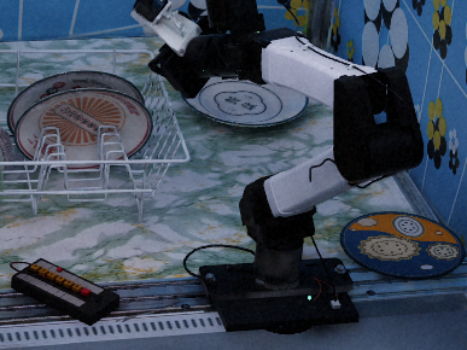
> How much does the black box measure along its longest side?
0.15 m
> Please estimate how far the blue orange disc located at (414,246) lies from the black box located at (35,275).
0.55 m
